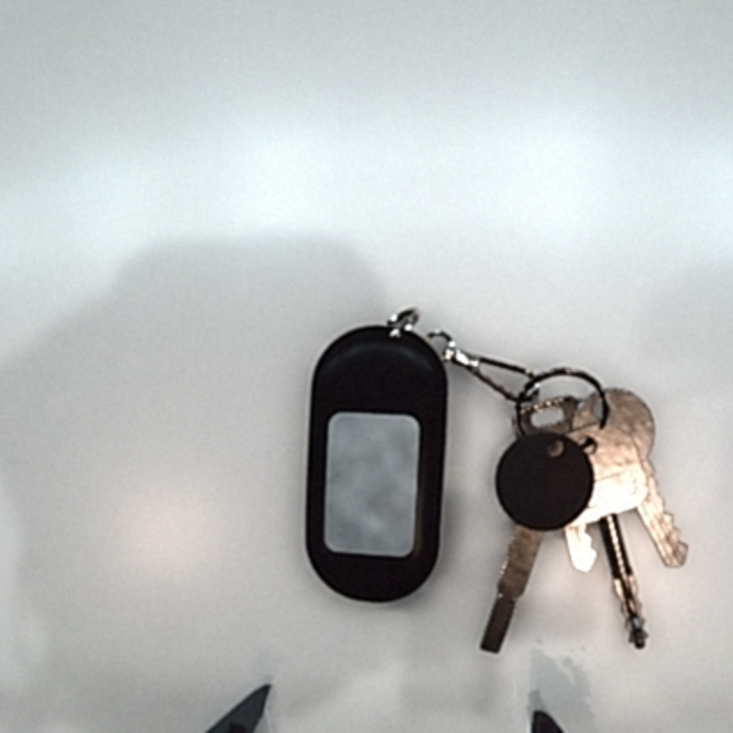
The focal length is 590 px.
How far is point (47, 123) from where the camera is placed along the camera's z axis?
0.634ft

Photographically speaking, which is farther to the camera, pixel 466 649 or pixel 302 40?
pixel 302 40

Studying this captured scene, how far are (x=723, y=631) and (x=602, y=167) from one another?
0.14 m

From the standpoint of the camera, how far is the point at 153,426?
17.1cm

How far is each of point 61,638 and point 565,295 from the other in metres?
0.20

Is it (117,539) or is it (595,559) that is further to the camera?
(117,539)

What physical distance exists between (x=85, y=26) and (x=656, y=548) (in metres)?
0.28

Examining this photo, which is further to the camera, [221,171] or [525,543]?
[221,171]

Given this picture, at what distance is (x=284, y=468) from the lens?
16.3 cm

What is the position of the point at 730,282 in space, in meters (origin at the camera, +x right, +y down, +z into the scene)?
(0.104, -0.028, 0.148)

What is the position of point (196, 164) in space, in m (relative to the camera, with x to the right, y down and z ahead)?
(-0.055, -0.065, 0.179)

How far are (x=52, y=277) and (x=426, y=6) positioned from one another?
15.2cm

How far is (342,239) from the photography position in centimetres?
16.8

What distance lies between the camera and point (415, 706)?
0.15 m

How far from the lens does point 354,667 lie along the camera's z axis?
0.506 ft

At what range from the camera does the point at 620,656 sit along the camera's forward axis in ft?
0.47

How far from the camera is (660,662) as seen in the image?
0.14 m

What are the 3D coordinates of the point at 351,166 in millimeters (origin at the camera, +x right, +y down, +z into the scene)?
(-6, -60, 170)

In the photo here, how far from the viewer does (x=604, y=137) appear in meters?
0.16

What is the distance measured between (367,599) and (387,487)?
0.03m

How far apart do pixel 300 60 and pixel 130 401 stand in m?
0.12
